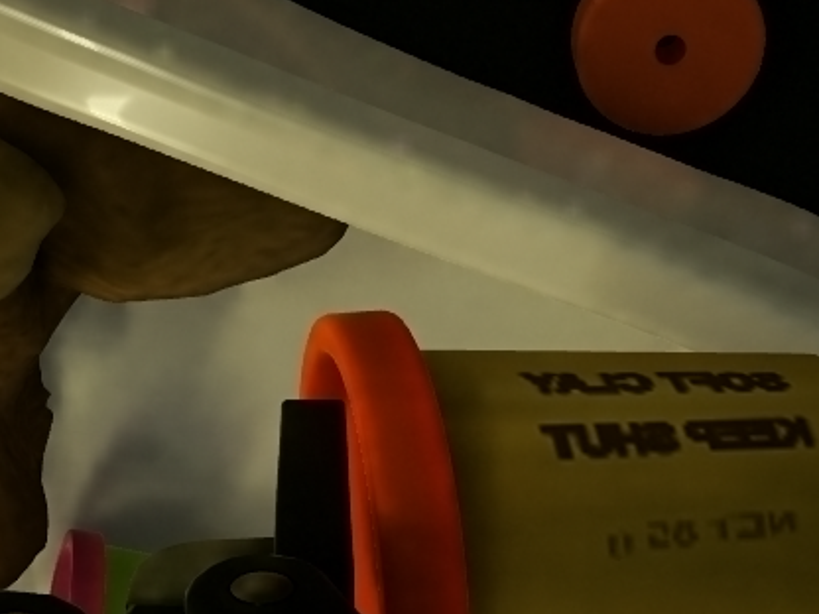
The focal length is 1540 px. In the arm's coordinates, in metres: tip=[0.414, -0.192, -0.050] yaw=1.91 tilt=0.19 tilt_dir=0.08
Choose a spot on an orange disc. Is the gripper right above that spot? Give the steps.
Orange disc: pixel (721, 24)
Spot straight below the gripper: (581, 404)
Offset right in the image ≈ 0.041 m
Offset up in the image ≈ -0.001 m
Image right, in the arm's axes = (cos(yaw), sin(yaw)) = (cos(1.91), sin(1.91)) = (-0.333, 0.943)
Image up, in the arm's axes = (-sin(yaw), cos(yaw)) = (-0.943, -0.333)
Move = offset right * image right + offset up * image up = 0.041 * (-0.333, 0.943) + (-0.001) * (-0.943, -0.333) = (-0.013, 0.039) m
Goal = tip + move = (0.414, -0.192) + (-0.013, 0.039) = (0.401, -0.153) m
Distance to move = sqrt((-0.013)^2 + 0.039^2) = 0.041 m
Lined up (within 0.02 m)? 0.041 >= 0.02, so no
